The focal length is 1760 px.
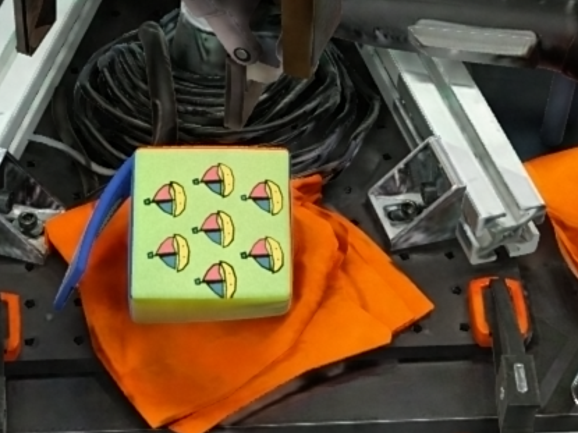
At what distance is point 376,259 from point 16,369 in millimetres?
203

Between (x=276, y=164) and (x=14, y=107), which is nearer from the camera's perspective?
(x=276, y=164)

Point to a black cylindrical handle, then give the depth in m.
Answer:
(463,20), 0.990 m

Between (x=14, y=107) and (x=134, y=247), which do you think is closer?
(x=134, y=247)

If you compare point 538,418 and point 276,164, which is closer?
point 276,164

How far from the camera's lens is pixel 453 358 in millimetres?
935

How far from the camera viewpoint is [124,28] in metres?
1.077

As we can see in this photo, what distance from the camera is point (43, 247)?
3.105 feet

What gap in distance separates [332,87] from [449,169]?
95 mm

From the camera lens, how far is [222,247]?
84.5 centimetres

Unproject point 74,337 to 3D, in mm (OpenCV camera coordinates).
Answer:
(-111, 63, 915)

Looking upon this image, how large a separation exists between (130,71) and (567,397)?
30.0 centimetres

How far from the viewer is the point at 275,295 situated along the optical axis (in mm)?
845

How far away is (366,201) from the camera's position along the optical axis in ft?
3.246

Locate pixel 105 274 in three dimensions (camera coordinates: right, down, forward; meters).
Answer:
(-0.096, 0.031, 0.923)

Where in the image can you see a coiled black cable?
(131, 66)

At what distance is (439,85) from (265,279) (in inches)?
8.97

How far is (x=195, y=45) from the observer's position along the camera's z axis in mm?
969

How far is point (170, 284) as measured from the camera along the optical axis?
0.842 m
